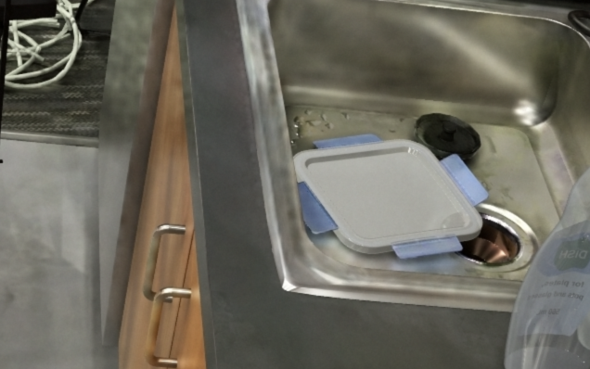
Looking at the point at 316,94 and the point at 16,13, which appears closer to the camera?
the point at 16,13

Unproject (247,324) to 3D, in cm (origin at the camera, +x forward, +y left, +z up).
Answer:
(124.0, 3.8, -11.1)

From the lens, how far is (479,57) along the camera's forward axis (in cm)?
177.7

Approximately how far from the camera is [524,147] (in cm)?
177.1

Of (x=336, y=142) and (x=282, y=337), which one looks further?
(x=336, y=142)

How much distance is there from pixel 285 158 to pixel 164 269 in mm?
412

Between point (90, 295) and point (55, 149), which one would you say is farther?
point (55, 149)

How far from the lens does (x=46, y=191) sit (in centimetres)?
274.4

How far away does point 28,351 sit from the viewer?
7.908ft

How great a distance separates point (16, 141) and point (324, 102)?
121.2 cm

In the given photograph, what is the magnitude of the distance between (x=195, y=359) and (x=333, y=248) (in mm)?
180

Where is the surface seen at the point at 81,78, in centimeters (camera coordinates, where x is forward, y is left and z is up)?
(305.4, 42.0, 20.9)

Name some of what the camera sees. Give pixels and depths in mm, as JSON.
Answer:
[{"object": "dish soap bottle", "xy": [585, 269], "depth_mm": 1169}, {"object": "container lid", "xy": [406, 192], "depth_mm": 1646}]

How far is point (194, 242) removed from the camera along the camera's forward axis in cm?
157.7

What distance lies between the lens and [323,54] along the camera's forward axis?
1753 millimetres

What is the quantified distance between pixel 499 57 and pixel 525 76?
42 mm

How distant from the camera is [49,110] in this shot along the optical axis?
115.93 inches

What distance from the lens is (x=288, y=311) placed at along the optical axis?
1261mm
